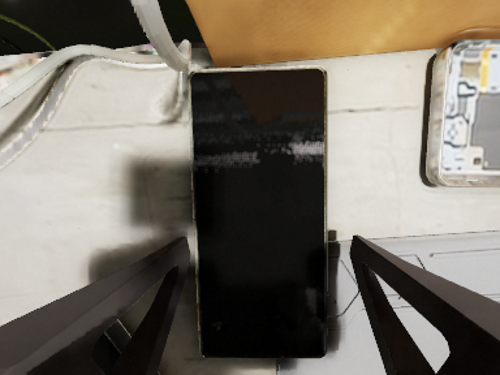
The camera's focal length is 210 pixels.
what's the side-to-side gap from the fingers to point <439, 155>
Answer in inches. Just the number. Count left as positive.
-3.7

How far does the black phone at <281, 119> sit to either side of the jaws in inches? Just the number. Positive means left.
-0.3

For alignment with point <87, 51>, is a rightward move of the end effector required? True or false?
False

